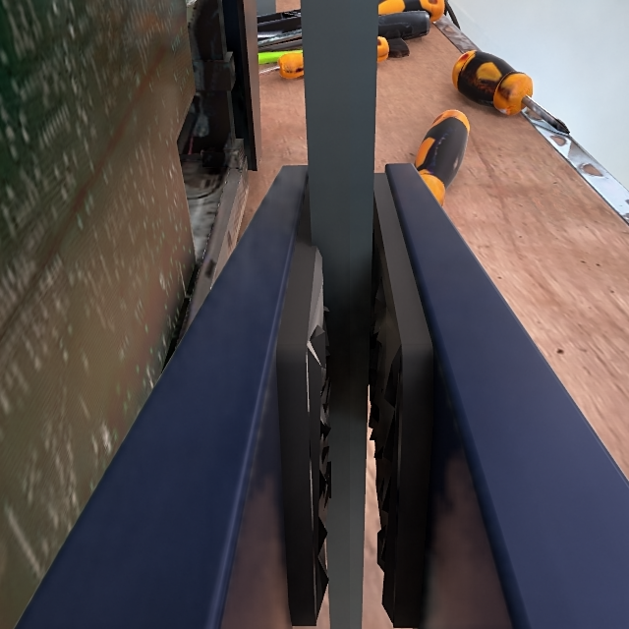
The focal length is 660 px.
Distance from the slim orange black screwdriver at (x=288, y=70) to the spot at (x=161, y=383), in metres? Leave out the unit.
0.495
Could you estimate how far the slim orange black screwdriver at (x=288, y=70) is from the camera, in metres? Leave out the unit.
0.496
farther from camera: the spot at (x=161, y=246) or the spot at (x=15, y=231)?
spot at (x=161, y=246)
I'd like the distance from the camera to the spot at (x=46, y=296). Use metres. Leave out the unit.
0.144
